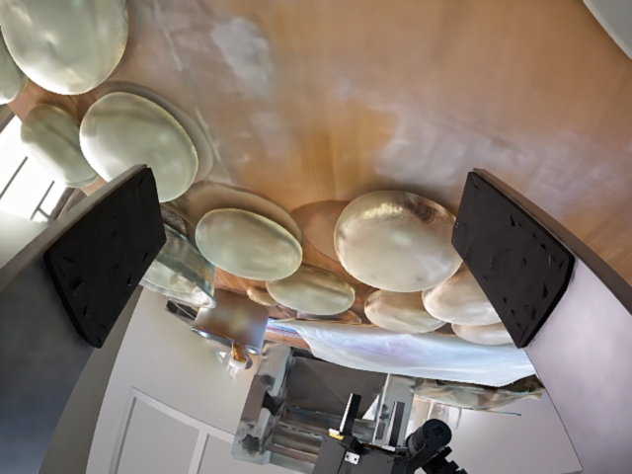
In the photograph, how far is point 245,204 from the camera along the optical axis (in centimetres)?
23.9

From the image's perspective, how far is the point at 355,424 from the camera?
2.750 ft

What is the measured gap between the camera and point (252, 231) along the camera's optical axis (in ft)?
0.773

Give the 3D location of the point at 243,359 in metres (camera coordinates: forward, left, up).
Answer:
(0.423, 0.109, -0.185)

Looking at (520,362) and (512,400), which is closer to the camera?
(520,362)

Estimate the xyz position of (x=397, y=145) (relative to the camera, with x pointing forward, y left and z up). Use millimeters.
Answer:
(150, -43, 48)

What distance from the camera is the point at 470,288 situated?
0.211 meters

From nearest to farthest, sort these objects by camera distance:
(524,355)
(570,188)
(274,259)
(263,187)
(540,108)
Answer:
(540,108) < (570,188) < (263,187) < (274,259) < (524,355)

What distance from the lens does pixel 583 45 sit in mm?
69

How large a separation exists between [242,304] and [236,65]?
408 millimetres

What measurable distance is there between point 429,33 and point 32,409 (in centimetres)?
15.5

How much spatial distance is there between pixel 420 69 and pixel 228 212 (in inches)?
7.15

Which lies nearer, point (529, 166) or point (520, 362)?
point (529, 166)

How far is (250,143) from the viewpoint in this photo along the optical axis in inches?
6.92

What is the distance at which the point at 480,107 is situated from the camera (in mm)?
115

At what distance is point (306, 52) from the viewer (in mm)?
116

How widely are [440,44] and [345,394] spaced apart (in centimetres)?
102.3

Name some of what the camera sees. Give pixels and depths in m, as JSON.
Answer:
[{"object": "flattened dough ball", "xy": [121, 137], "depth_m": 0.149}]
